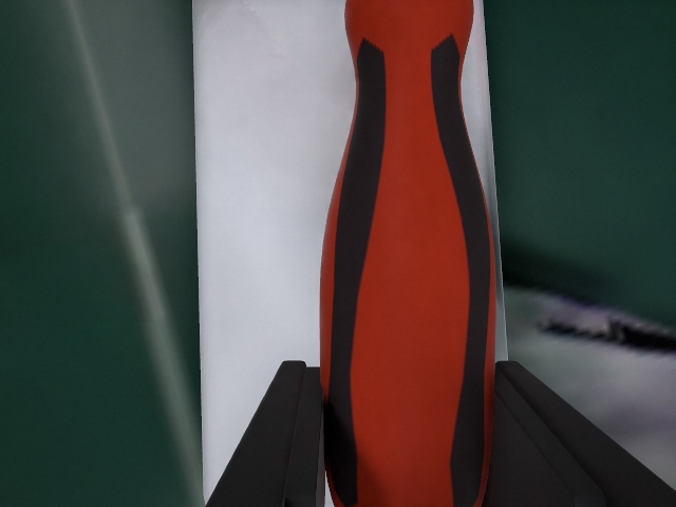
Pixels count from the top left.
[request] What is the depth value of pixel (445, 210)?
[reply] I'd estimate 77 mm.
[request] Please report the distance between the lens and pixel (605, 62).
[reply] Roughly 164 mm.
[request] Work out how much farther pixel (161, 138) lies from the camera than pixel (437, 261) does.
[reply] Approximately 87 mm.
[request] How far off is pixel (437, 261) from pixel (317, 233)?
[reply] My estimate is 70 mm.
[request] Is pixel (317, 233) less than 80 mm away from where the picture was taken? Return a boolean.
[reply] false
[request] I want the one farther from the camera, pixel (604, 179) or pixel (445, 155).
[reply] Pixel (604, 179) is farther.
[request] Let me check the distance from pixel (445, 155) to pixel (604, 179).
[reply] About 104 mm.
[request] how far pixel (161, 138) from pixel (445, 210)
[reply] 110 mm
